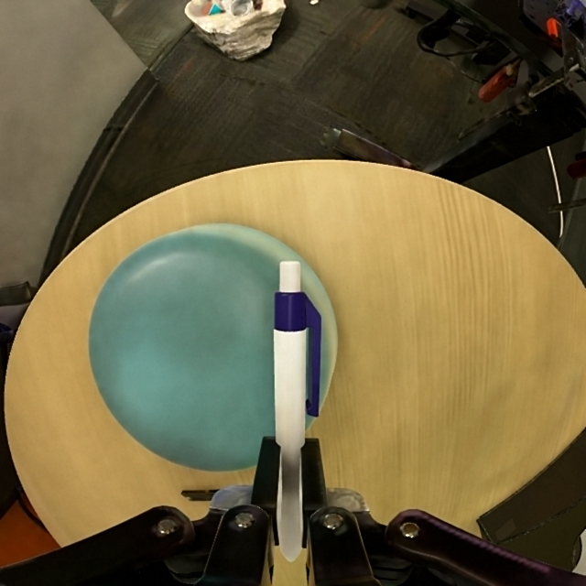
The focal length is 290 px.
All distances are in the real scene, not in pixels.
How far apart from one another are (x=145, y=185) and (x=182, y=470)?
3.195 ft

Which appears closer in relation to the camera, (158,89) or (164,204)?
(164,204)

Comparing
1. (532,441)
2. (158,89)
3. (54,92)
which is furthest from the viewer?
(158,89)

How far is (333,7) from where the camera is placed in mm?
806

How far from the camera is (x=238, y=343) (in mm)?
135

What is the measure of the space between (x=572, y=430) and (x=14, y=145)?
127.8 centimetres

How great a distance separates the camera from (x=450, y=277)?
198 mm

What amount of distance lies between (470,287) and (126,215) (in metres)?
0.270

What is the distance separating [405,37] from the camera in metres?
0.818

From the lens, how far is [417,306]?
201 millimetres

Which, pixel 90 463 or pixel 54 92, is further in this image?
pixel 54 92

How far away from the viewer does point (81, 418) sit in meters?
0.219

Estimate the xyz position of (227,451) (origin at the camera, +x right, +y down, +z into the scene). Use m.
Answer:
(-0.036, 0.087, 0.143)

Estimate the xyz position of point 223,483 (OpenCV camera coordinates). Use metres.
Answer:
(-0.062, 0.172, 0.222)

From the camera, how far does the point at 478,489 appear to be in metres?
0.223

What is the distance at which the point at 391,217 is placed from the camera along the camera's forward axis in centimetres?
19.4

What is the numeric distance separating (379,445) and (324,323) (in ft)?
0.446
